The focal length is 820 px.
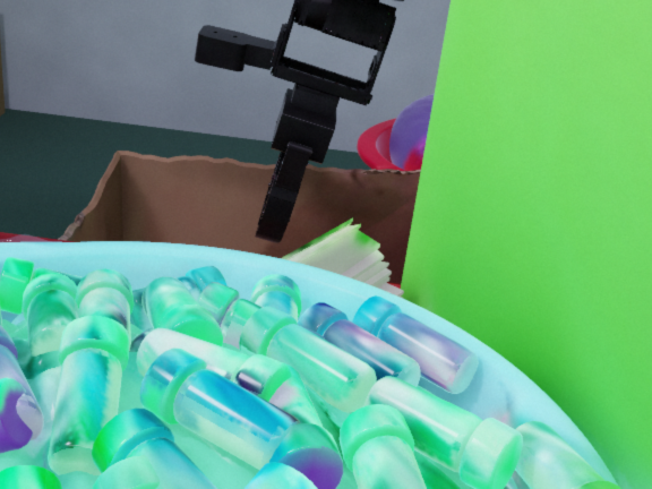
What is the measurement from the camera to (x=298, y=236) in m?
1.037

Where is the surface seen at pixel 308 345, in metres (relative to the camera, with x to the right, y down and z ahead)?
(-0.006, 0.035, 0.279)

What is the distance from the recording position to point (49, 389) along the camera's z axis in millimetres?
258

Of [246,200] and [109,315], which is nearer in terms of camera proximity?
[109,315]

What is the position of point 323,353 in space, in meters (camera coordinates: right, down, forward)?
(-0.001, 0.037, 0.276)

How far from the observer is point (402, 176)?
0.995 metres

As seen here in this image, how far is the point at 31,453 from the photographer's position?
0.240 m

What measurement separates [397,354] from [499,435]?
5.9 cm

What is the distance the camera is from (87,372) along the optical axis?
243mm

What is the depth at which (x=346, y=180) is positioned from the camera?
1008mm

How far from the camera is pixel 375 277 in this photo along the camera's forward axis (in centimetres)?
44.2

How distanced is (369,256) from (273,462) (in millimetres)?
229

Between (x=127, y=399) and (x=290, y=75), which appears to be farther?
(x=290, y=75)

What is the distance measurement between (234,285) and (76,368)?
0.402ft

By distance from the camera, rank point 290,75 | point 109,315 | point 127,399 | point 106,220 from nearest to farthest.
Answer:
point 127,399 → point 109,315 → point 290,75 → point 106,220

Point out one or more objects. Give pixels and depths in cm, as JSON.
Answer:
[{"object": "small cylindrical container", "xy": [370, 459], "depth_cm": 23.2}]

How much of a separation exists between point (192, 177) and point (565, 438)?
2.535ft

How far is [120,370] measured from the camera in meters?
0.254
